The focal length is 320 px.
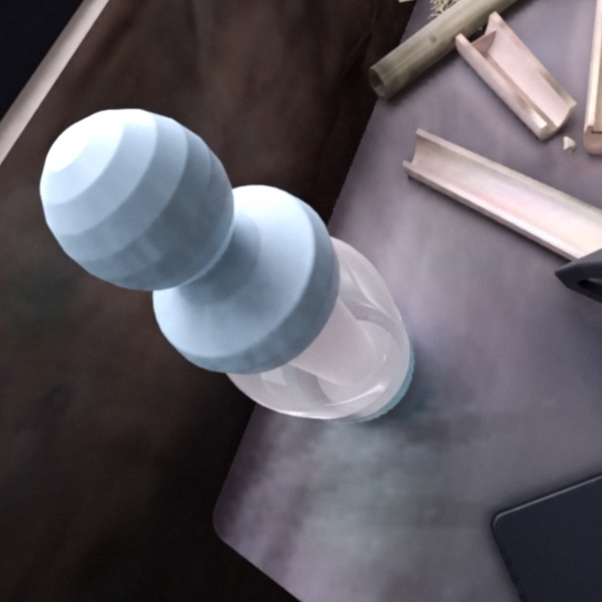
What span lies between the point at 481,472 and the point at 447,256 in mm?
147

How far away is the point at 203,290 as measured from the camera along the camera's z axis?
0.290ft

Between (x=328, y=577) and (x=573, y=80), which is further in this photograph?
(x=573, y=80)

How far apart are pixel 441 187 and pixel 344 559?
273 mm

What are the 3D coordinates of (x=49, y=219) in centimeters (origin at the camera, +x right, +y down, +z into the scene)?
(-4.8, -1.6, 6.1)

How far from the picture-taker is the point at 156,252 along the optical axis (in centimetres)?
6.2

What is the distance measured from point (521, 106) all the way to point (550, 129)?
28 millimetres

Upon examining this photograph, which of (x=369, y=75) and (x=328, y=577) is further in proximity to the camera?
(x=369, y=75)

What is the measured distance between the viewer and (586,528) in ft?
0.540

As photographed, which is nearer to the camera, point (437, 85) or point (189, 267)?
point (189, 267)

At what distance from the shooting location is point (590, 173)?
22.9 centimetres

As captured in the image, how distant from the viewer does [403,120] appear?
309 millimetres

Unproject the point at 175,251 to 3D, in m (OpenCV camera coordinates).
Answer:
(-0.025, -0.010, 0.063)

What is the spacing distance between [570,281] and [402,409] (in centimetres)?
12.8

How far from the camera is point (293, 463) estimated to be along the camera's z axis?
24.0cm

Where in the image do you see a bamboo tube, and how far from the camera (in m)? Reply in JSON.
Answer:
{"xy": [414, 50], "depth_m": 0.295}

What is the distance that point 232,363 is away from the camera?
9.1 centimetres

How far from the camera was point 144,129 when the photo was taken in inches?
2.31
